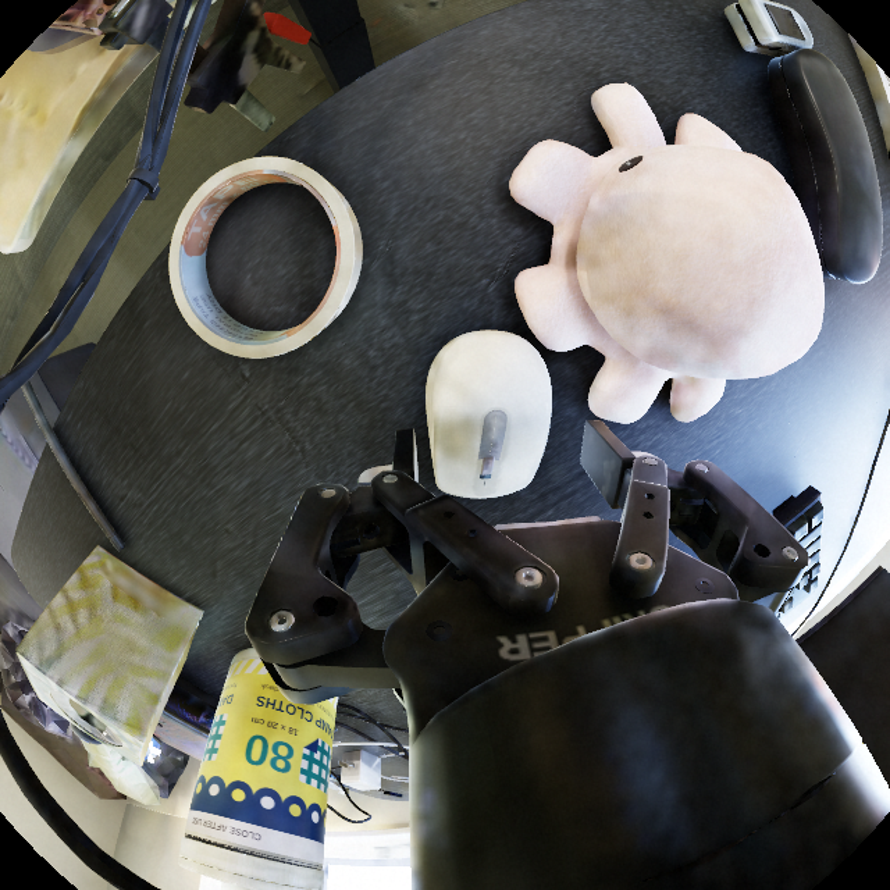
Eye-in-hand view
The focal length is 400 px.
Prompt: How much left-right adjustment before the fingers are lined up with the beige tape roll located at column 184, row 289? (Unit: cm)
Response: 14.4 to the left

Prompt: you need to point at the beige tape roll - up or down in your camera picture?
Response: up

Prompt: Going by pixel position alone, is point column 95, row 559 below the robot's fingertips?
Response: yes

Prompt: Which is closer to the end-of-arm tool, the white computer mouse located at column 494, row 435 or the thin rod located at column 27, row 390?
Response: white computer mouse

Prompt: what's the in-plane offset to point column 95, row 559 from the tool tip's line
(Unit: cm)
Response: 30.9 to the left and 11.1 down

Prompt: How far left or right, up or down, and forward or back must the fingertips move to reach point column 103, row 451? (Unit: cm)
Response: 25.9 to the left, 2.1 down and 4.1 forward

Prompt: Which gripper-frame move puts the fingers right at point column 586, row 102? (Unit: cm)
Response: 5.1 to the right, 16.8 up and 4.3 forward

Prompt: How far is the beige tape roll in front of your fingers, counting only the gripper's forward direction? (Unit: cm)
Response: 1.7

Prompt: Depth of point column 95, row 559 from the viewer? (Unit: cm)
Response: 22.6

